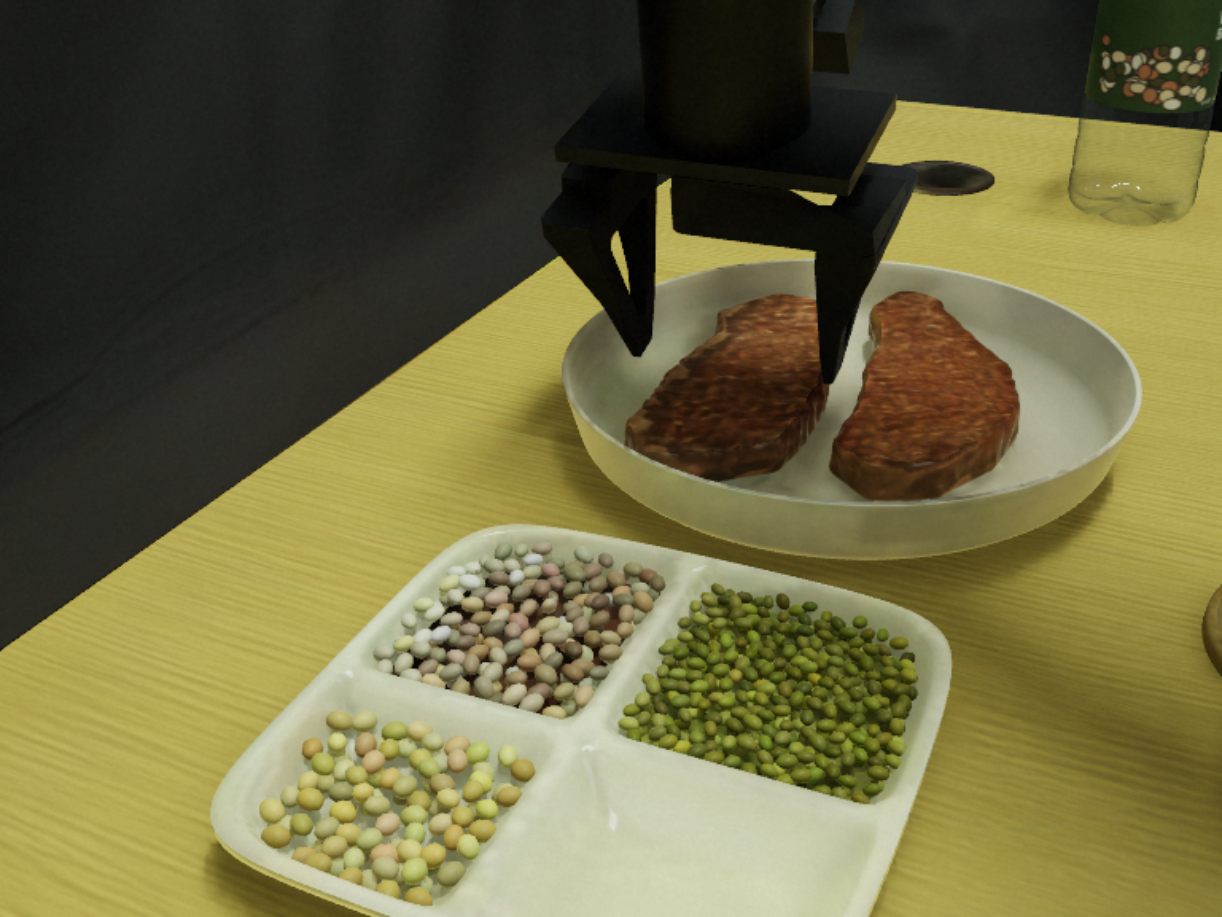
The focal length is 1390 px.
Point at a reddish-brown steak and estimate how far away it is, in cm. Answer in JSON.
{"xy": [939, 400], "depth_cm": 52.3}
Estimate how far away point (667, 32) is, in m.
0.437
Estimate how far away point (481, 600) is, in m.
0.426
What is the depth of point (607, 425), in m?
0.540
